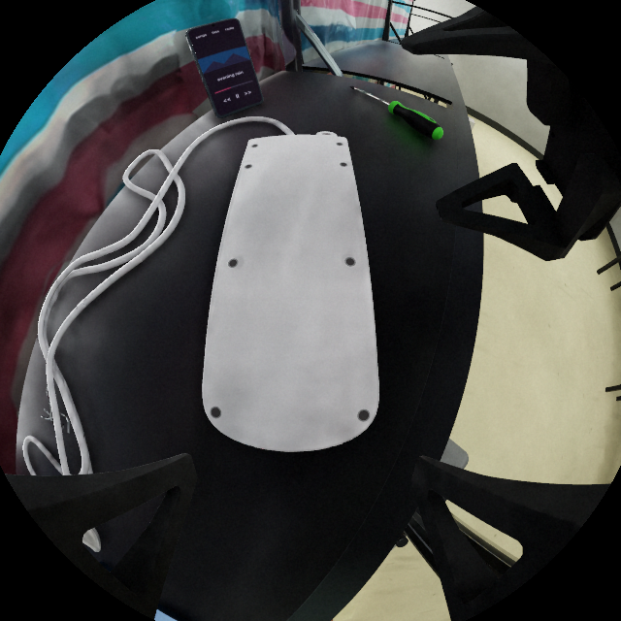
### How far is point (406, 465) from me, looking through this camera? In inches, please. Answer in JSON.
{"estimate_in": 4.8}

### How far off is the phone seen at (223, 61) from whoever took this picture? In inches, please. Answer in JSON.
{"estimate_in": 7.0}

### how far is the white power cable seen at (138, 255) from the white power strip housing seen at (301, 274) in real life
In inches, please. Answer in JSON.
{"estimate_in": 5.7}

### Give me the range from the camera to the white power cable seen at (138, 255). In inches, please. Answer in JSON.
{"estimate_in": 6.4}

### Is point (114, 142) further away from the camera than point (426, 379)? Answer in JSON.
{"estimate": true}

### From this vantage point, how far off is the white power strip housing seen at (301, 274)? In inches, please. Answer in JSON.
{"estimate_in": 5.2}

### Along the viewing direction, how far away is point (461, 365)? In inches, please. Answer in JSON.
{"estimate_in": 5.6}

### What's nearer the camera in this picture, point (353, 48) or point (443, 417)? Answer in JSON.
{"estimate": "point (443, 417)"}

